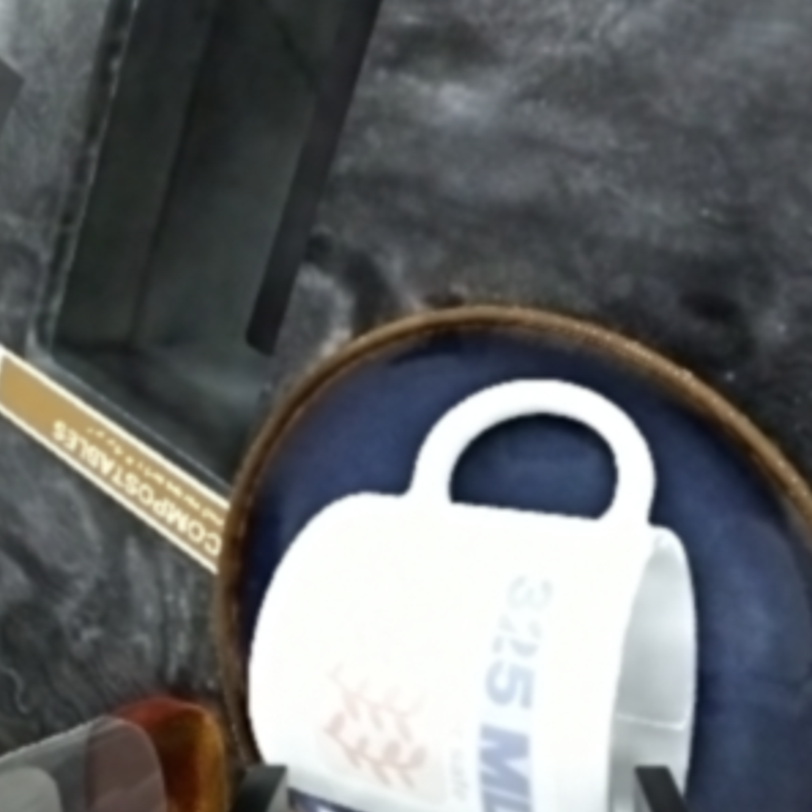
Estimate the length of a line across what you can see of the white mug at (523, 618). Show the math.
True size ≈ 11.9 cm
Opposite edges: (295, 540), (696, 677)
Size in pixels = √((696 − 295)² + (677 − 540)²) = 424 px
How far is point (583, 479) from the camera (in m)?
0.24
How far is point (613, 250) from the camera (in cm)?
24.5
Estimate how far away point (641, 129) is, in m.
0.24
